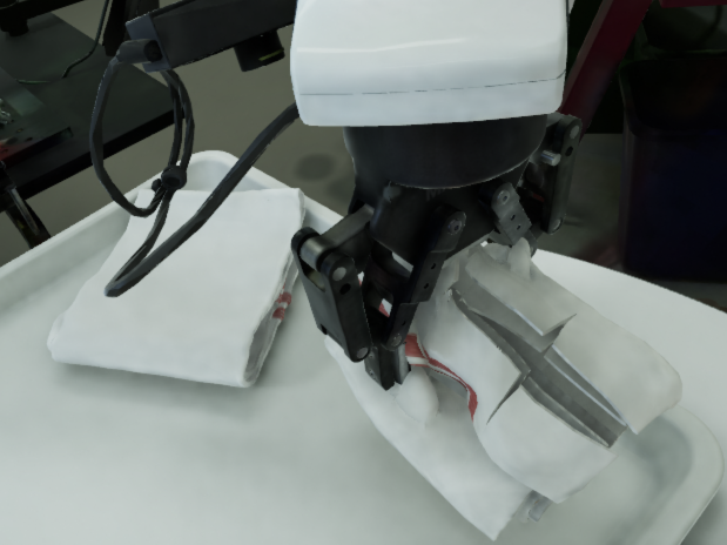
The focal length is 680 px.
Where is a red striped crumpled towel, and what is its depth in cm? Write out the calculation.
Position in the image: (484, 431)
Edge pixels: (404, 457), (580, 299)
Size in the image = √((580 - 404)² + (457 - 299)²) = 237 px
True size ≈ 10.5 cm
Depth = focal length × true size / size in the image = 680 × 10.5 / 237 = 30.1 cm
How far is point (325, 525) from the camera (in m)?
0.362
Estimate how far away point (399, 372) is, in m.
0.308
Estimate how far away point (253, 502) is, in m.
0.378
